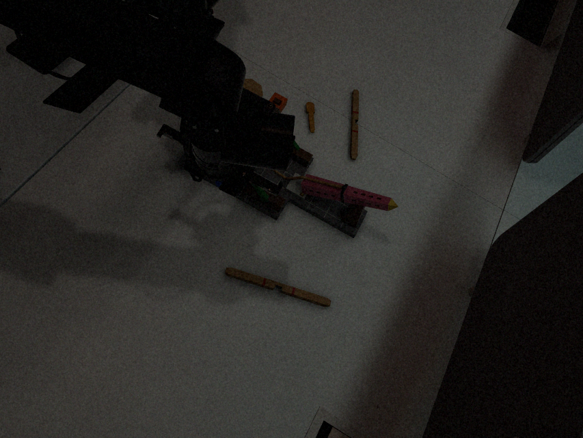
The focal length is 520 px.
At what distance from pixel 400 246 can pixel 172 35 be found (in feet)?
1.826

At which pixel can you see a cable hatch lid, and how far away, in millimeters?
[555,32], 1250 millimeters

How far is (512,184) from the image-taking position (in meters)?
1.031

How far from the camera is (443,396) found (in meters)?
0.740

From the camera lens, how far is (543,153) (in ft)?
3.197

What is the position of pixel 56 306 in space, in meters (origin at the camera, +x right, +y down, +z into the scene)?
(-0.325, 0.121, 0.712)

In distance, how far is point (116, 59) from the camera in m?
0.458

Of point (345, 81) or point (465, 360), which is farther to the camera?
point (345, 81)

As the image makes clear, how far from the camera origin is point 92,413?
66.1 centimetres

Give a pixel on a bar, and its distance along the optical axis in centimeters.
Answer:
[320,300], 80.0 centimeters

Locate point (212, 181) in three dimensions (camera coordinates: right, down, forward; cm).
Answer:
(-13.0, -6.1, 85.4)

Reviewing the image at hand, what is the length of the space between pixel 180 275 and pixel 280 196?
8.42 inches

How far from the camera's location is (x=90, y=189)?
806 millimetres

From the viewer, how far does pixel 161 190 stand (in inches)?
32.86

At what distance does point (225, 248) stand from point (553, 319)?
46.4 centimetres

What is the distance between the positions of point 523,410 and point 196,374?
41.1 centimetres

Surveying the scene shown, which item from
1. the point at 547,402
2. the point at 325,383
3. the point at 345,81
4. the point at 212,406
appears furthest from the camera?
the point at 345,81

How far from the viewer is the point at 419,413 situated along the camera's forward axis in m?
0.764

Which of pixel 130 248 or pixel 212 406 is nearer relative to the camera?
pixel 212 406
